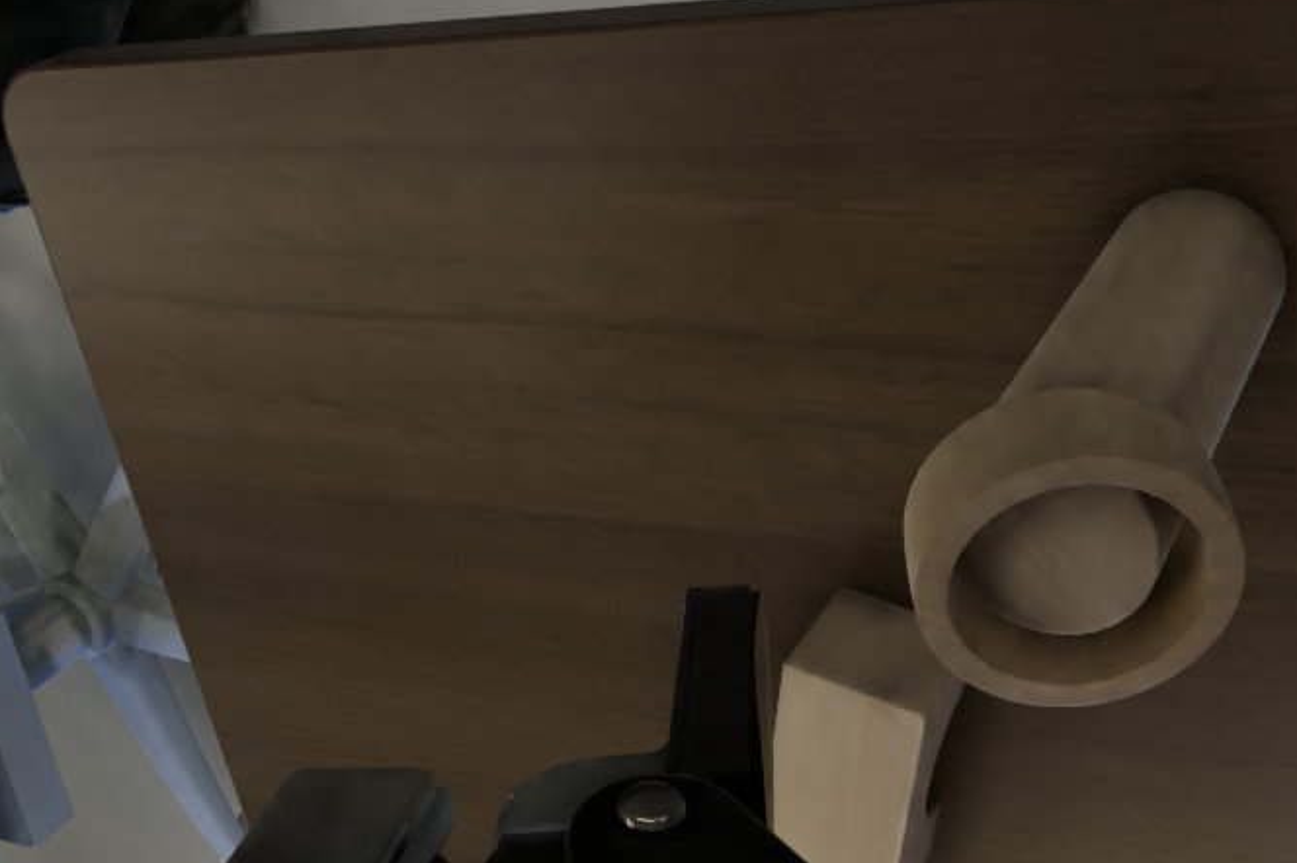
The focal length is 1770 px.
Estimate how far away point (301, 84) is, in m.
0.365
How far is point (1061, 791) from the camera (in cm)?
35.9
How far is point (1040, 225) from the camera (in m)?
0.307
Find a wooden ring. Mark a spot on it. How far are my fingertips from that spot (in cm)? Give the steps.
Where the fingertips would meet: at (1117, 638), depth ~ 16.5 cm
Wooden ring: at (1049, 448), depth ~ 21.0 cm
Ahead = object depth - fingertip depth = 21.0 - 16.5 = 4.5 cm
Right of the fingertips ~ 0.2 cm
Down from the fingertips ~ -1.6 cm
Distance = sqrt(ahead**2 + right**2 + down**2) = sqrt(4.5**2 + 0.2**2 + (-1.6)**2) = 4.8 cm
